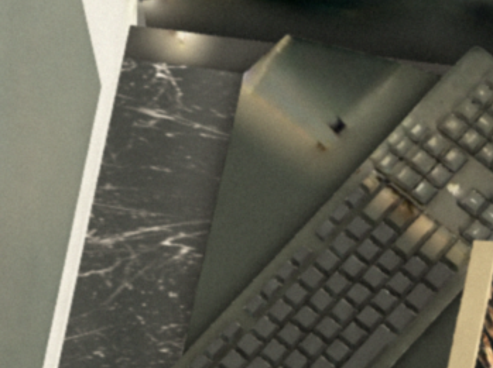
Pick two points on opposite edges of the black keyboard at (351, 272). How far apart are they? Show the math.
Real span ≈ 13.1 cm
Endpoints: (303, 227), (419, 335)
Span in the image = √((419 − 303)² + (335 − 227)²) = 158 px
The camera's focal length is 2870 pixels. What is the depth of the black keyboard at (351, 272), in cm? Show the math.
Distance from the camera = focal length × real span ÷ span in the image = 2870 × 13.1 ÷ 158 = 238.0 cm
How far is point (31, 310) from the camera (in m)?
1.791
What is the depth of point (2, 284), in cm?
168.2
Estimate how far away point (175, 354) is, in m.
2.350
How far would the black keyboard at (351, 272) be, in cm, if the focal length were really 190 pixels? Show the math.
Distance from the camera = focal length × real span ÷ span in the image = 190 × 13.1 ÷ 158 = 15.8 cm
